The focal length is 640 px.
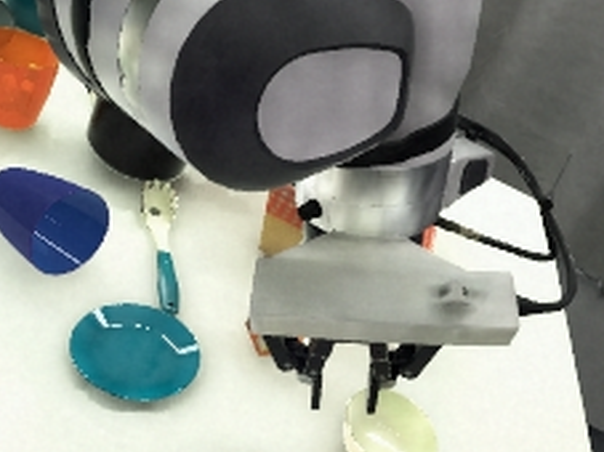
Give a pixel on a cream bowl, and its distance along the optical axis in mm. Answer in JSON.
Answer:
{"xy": [416, 448], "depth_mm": 520}

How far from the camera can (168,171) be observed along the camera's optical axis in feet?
2.270

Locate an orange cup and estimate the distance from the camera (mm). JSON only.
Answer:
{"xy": [19, 86], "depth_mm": 652}

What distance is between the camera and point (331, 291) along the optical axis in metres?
0.315

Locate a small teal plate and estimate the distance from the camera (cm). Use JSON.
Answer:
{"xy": [105, 341], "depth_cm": 51.3}

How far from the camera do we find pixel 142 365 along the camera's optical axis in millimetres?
507

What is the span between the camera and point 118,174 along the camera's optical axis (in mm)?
700

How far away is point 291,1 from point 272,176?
0.220 ft

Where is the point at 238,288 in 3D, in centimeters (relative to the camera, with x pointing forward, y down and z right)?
(62.5, 6.3, -5.7)

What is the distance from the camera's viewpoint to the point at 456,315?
1.001 ft

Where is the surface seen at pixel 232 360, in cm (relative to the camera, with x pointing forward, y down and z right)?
(54.9, 11.7, -5.5)

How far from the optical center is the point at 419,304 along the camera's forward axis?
30.9 cm

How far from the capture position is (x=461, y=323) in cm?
30.2

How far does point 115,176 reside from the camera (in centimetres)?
69.5

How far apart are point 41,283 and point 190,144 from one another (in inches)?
13.60

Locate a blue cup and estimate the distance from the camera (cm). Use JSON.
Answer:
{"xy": [62, 232], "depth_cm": 58.5}

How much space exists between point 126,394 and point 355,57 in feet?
1.076

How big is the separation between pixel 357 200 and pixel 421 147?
0.043 metres
